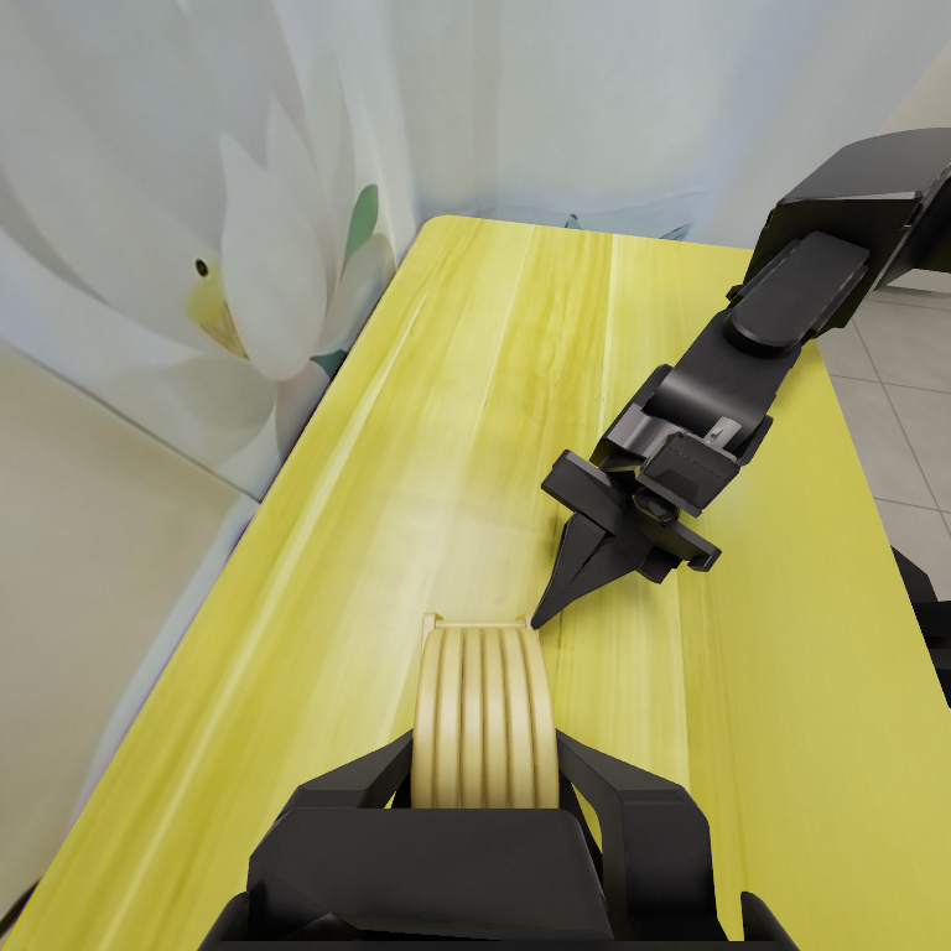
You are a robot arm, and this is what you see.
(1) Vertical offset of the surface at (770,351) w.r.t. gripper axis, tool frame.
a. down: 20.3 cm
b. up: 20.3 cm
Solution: b.
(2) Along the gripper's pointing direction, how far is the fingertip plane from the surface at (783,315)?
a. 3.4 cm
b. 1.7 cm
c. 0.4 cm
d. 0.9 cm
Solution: a.
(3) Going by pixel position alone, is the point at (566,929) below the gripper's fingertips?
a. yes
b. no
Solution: a.
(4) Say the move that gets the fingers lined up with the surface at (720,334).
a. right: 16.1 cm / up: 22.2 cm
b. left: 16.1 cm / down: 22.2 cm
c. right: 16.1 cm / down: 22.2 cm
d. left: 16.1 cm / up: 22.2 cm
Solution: a.
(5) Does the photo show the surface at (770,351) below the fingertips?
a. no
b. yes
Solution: a.
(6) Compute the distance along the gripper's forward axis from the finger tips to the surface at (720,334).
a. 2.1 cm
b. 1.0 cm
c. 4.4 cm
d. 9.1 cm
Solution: c.
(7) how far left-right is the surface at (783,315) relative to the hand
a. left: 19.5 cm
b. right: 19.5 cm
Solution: b.
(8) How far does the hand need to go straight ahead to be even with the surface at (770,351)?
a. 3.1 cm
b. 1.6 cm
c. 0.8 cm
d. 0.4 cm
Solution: a.
